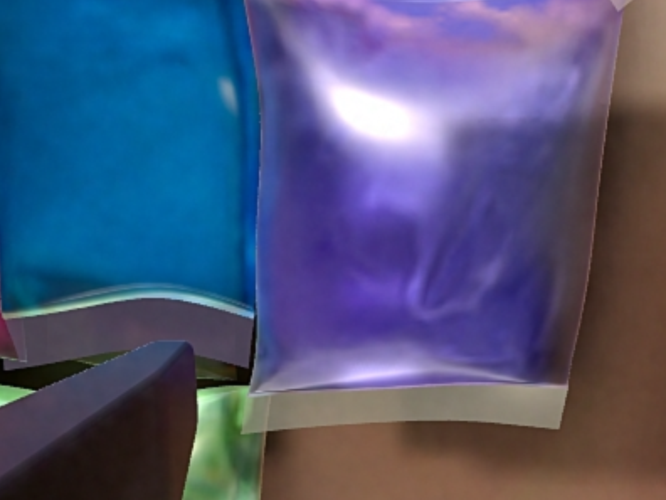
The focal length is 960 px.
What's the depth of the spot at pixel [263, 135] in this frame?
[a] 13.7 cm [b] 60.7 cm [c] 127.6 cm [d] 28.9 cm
a
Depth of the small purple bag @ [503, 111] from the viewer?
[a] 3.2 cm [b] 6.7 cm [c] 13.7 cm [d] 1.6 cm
c
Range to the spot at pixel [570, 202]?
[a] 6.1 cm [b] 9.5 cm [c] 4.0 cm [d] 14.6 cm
d
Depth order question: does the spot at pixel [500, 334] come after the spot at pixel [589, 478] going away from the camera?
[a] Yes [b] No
b
